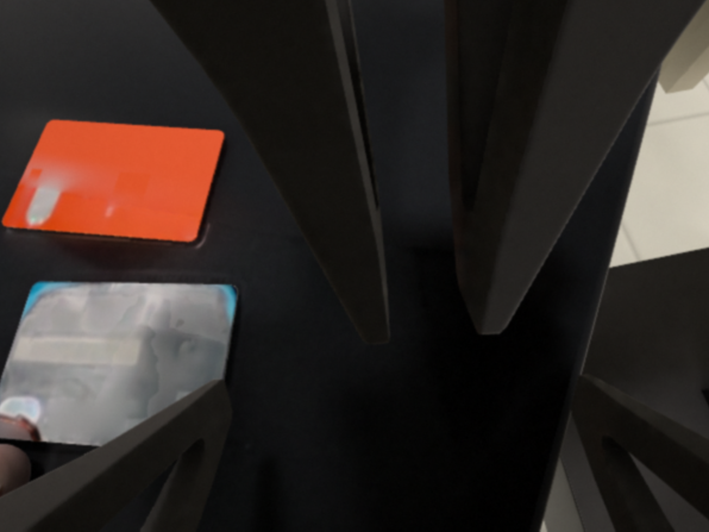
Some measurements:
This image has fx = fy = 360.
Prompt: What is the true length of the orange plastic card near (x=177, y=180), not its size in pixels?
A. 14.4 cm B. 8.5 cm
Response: B

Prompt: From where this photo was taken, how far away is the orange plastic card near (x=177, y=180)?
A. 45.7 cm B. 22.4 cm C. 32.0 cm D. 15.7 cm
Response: D

